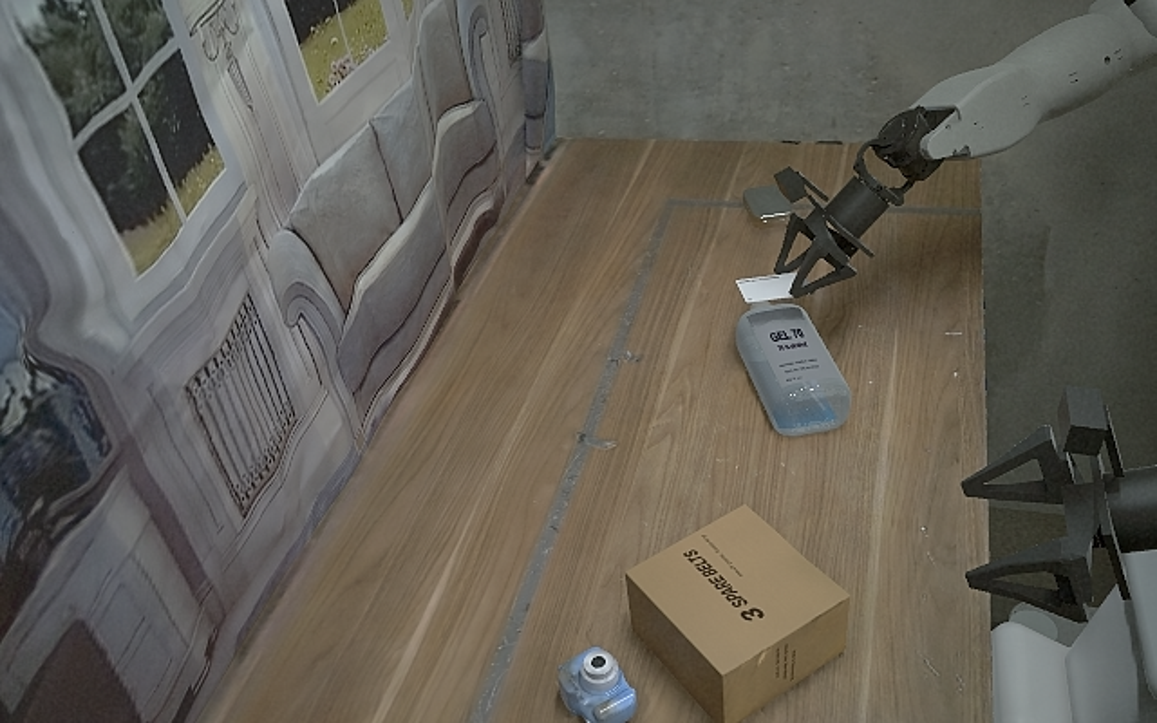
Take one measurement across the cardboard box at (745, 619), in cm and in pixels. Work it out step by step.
Actual size ≈ 16.8 cm
Opposite edges: (688, 536), (791, 685)
Size in pixels = √((791 − 688)² + (685 − 536)²) = 181 px
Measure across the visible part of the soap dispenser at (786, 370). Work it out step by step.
Actual size ≈ 9.8 cm
Opposite edges: (754, 386), (828, 352)
Size in pixels = √((828 − 754)² + (386 − 352)²) = 81 px
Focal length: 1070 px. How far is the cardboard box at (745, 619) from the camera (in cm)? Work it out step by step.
Distance = focal length × actual size / size in pixels = 1070 × 16.8 / 181 = 99.3 cm
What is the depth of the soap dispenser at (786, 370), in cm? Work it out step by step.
Distance = focal length × actual size / size in pixels = 1070 × 9.8 / 81 = 129.5 cm
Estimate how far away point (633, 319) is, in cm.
151.9
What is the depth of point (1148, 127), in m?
1.72
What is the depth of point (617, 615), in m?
1.11
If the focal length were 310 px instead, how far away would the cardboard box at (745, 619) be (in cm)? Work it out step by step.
Distance = focal length × actual size / size in pixels = 310 × 16.8 / 181 = 28.8 cm
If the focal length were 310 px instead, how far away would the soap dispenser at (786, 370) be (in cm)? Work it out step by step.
Distance = focal length × actual size / size in pixels = 310 × 9.8 / 81 = 37.5 cm
